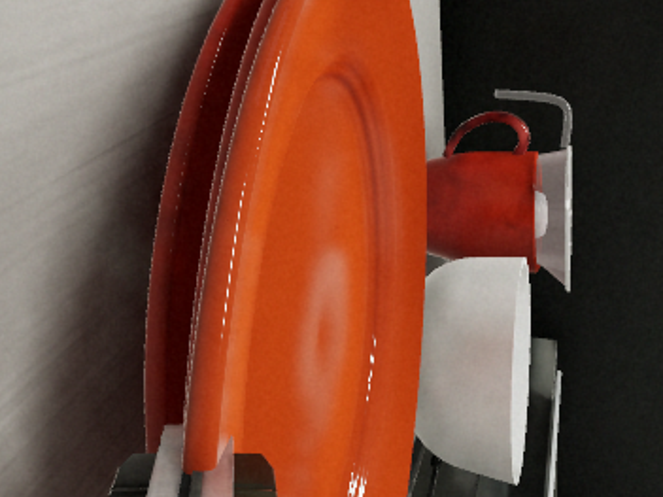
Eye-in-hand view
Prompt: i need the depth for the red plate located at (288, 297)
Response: 216 mm

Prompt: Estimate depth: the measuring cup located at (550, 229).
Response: 511 mm

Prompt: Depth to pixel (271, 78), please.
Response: 137 mm

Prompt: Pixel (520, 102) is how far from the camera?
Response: 661 mm

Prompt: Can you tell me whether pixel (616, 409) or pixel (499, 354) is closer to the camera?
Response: pixel (499, 354)

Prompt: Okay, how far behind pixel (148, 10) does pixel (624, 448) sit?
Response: 588 mm

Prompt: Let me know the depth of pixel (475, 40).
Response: 647 mm

